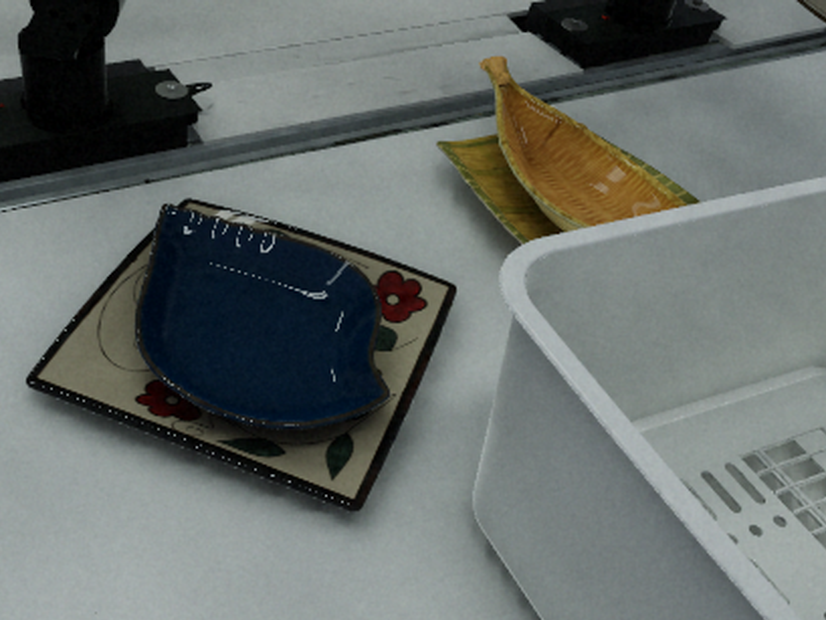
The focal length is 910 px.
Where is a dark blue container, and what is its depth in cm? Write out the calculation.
Location: (221, 344)
Endpoints: (139, 295), (373, 358)
Size in the image = √((373 - 139)² + (358 - 295)²) = 242 px
Actual size ≈ 15.0 cm
Depth = focal length × actual size / size in the image = 910 × 15.0 / 242 = 56.4 cm
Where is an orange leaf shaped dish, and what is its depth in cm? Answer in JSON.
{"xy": [568, 162], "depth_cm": 73.4}
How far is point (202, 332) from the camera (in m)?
0.575
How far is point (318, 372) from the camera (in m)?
0.562
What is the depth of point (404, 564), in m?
0.494
